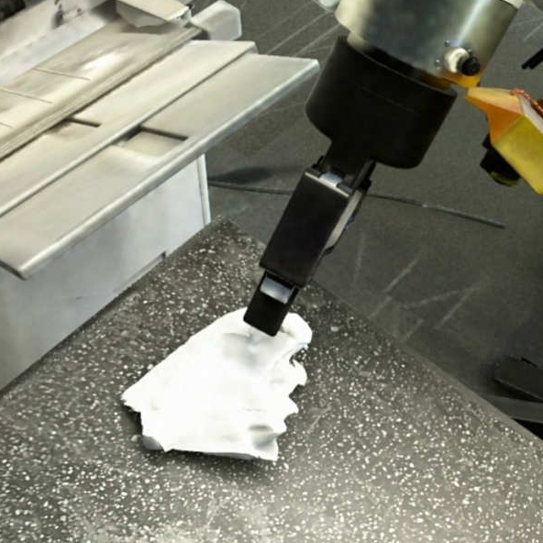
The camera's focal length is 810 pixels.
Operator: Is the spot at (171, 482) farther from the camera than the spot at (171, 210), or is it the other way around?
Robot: spot at (171, 210)
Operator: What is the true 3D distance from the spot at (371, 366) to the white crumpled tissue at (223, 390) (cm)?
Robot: 11
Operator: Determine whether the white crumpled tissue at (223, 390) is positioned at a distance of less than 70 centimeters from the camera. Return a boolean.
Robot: True
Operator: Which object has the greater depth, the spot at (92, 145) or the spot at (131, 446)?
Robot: spot at (92, 145)
